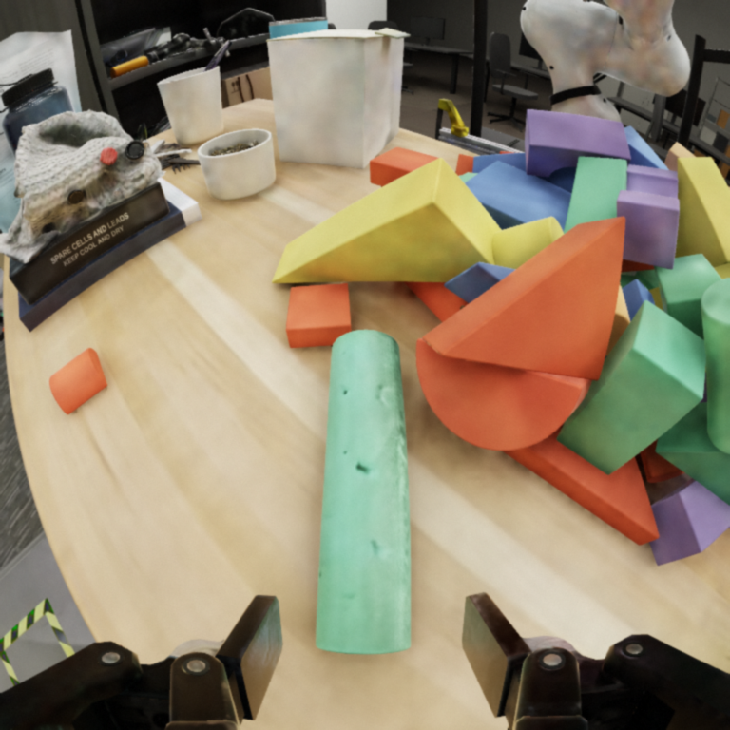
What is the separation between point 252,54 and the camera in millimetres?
1143

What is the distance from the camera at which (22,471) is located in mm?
1070

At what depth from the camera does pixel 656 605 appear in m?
0.126

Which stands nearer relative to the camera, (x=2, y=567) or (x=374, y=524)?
(x=374, y=524)

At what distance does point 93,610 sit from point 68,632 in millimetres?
1333

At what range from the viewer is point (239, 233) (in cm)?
30.7

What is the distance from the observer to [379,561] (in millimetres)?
125

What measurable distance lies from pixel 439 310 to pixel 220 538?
0.618 feet

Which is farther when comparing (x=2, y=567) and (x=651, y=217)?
(x=2, y=567)

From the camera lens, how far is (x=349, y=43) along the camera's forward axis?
0.261 m

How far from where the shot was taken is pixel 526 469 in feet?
0.594

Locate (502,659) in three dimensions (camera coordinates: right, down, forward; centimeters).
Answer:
(3.1, 6.7, 6.1)

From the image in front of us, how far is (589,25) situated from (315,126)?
1.283ft

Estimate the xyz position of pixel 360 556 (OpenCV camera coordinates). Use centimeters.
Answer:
(-0.2, 7.2, 12.6)

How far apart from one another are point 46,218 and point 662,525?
18.77 inches

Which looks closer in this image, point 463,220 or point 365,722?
point 365,722

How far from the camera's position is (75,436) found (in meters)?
0.187

